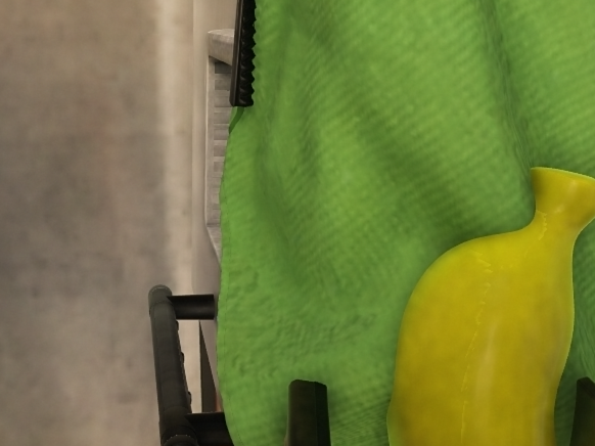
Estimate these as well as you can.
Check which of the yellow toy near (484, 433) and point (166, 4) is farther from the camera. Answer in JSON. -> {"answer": "point (166, 4)"}
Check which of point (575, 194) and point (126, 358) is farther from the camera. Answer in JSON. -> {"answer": "point (126, 358)"}
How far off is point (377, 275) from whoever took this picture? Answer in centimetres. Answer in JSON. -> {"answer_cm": 16.5}
